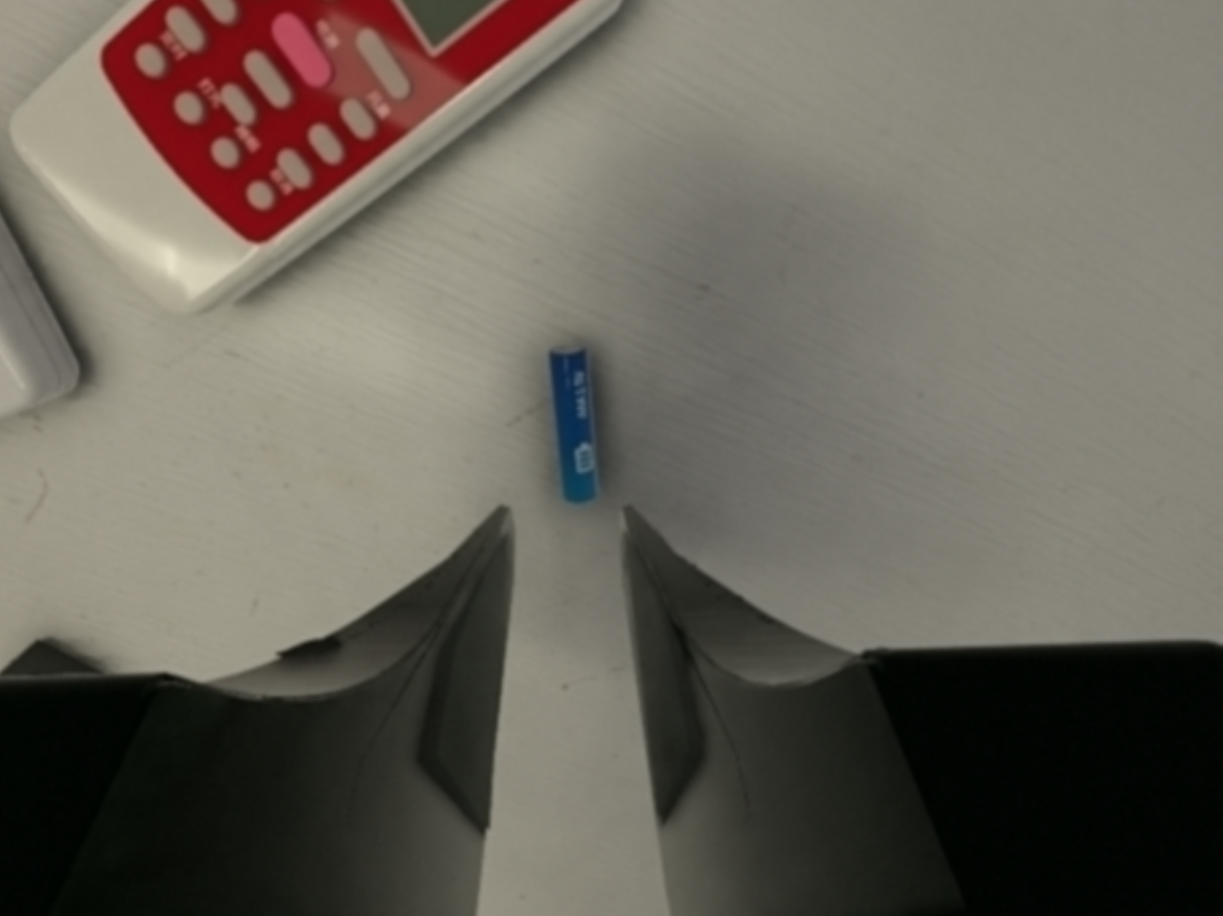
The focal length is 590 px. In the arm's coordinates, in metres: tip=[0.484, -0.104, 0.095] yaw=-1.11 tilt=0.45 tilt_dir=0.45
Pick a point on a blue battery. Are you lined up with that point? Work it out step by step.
Blue battery: at (564, 394)
Where the gripper would land: (562, 454)
Error right in the image ~ 0.001 m
Error up in the image ~ 0.017 m
Image right, in the arm's axes = (cos(yaw), sin(yaw)) = (cos(-1.11), sin(-1.11)) = (0.445, -0.896)
Image up, in the arm's axes = (-sin(yaw), cos(yaw)) = (0.896, 0.445)
Move = error right * image right + error up * image up = 0.001 * (0.445, -0.896) + 0.017 * (0.896, 0.445) = (0.016, 0.007) m
Target = tip + move = (0.484, -0.104) + (0.016, 0.007) = (0.500, -0.097) m
Length of the move = sqrt(0.016**2 + 0.007**2) = 0.017 m
Lined up (within 0.02 m)? 0.017 < 0.02, so yes
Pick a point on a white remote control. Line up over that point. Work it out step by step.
White remote control: at (287, 1)
Where the gripper would land: (562, 454)
Error right in the image ~ -0.048 m
Error up in the image ~ 0.103 m
Image right, in the arm's axes = (cos(yaw), sin(yaw)) = (cos(-1.11), sin(-1.11)) = (0.445, -0.896)
Image up, in the arm's axes = (-sin(yaw), cos(yaw)) = (0.896, 0.445)
Move = error right * image right + error up * image up = -0.048 * (0.445, -0.896) + 0.103 * (0.896, 0.445) = (0.071, 0.089) m
Target = tip + move = (0.484, -0.104) + (0.071, 0.089) = (0.555, -0.015) m
Length of the move = sqrt(0.071**2 + 0.089**2) = 0.114 m
Lined up to begin with (within 0.02 m)? 0.114 >= 0.02, so no
